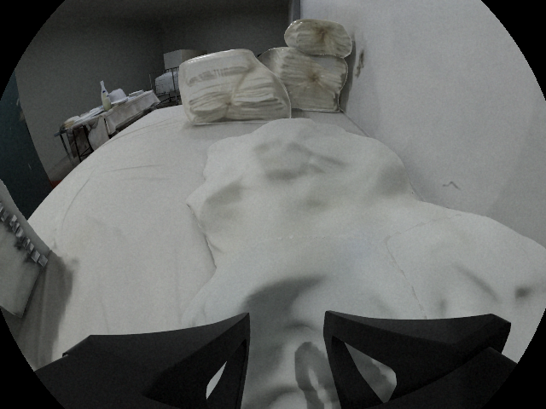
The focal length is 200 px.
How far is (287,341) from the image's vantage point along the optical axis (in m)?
0.114

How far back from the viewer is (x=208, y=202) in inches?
13.20

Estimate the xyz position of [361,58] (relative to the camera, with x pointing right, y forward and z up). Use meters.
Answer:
(0.433, 0.737, 0.717)

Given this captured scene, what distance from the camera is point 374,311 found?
11.1cm

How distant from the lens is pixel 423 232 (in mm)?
183

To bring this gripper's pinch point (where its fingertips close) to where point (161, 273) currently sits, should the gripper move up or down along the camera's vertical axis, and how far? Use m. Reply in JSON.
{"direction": "down", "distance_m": 0.058}

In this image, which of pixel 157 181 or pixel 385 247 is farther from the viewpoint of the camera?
pixel 157 181

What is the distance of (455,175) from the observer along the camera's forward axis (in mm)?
325

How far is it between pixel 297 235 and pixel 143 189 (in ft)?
1.486

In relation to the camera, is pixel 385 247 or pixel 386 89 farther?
pixel 386 89

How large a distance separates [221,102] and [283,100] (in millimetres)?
270

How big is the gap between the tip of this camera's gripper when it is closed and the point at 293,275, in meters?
0.042

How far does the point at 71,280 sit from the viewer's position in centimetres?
24.0

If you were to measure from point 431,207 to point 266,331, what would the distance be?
31.0 centimetres

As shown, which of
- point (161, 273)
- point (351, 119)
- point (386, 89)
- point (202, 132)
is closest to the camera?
point (161, 273)

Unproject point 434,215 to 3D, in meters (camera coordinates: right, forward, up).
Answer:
(0.226, 0.218, -0.015)

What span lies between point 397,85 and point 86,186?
44.72 inches

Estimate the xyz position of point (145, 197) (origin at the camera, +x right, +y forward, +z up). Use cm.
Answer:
(-32.4, 44.0, 1.8)

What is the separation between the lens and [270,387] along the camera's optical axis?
9.0 centimetres

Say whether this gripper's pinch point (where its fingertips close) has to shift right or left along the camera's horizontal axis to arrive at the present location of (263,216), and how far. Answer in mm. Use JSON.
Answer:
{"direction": "left", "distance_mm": 23}

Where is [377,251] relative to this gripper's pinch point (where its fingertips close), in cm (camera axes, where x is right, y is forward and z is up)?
(8.7, 7.5, 1.5)

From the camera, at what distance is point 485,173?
23.2 cm

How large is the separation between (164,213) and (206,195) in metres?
0.135

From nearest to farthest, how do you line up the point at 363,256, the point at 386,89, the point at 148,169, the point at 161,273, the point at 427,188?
the point at 363,256 → the point at 161,273 → the point at 427,188 → the point at 148,169 → the point at 386,89

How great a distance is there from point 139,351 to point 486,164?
497mm

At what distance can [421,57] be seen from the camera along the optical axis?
350 mm

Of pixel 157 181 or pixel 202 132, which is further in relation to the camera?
pixel 202 132
